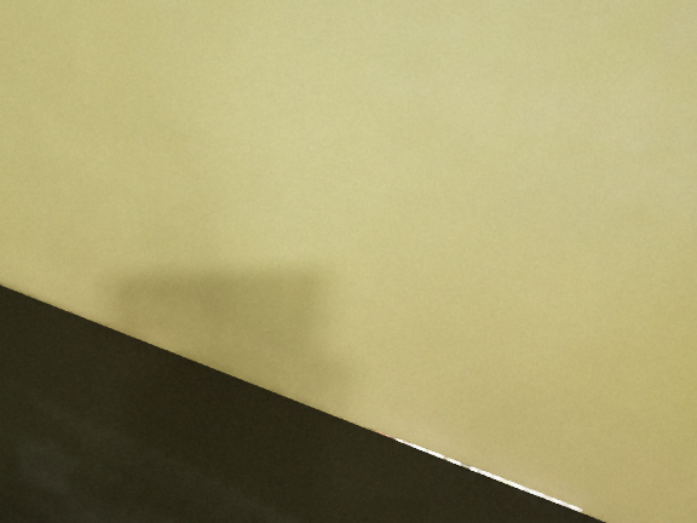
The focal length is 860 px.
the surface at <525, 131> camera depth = 31.1 cm
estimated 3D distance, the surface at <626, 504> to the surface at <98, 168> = 30.5 cm
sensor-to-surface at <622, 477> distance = 40.0 cm
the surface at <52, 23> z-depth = 38.7 cm
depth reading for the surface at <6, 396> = 47.1 cm
